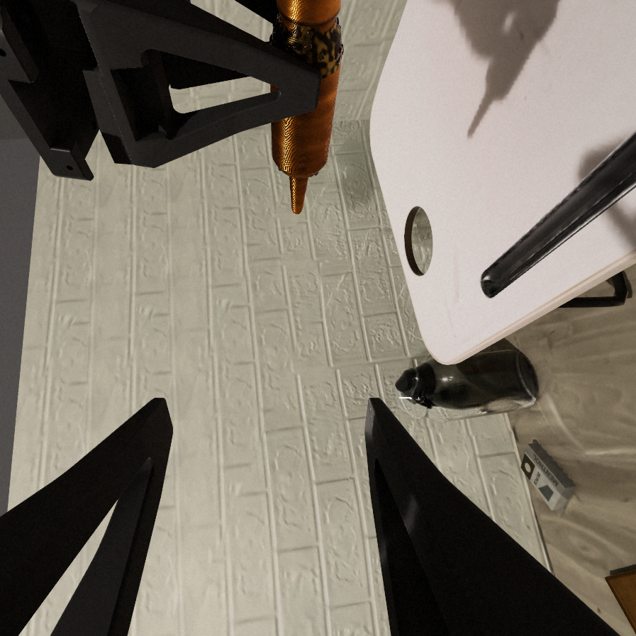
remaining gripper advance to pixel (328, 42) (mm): 94
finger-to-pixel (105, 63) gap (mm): 121
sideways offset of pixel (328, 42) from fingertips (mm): 19 to the right
